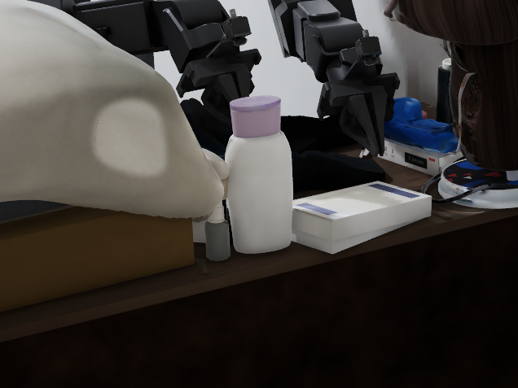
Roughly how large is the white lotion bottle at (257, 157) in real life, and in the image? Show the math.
True size ≈ 19.2 cm
Opposite edges: (254, 96), (263, 252)
Size in the image = √((263 − 254)² + (252 − 96)²) = 156 px
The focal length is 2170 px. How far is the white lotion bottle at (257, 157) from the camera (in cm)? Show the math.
Depth = focal length × true size ÷ size in the image = 2170 × 19.2 ÷ 156 = 267.1 cm
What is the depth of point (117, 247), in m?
2.551
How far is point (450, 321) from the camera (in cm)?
285.7
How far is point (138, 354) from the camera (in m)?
2.629
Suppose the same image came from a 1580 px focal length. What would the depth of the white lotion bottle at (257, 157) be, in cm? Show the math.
Depth = focal length × true size ÷ size in the image = 1580 × 19.2 ÷ 156 = 194.5 cm
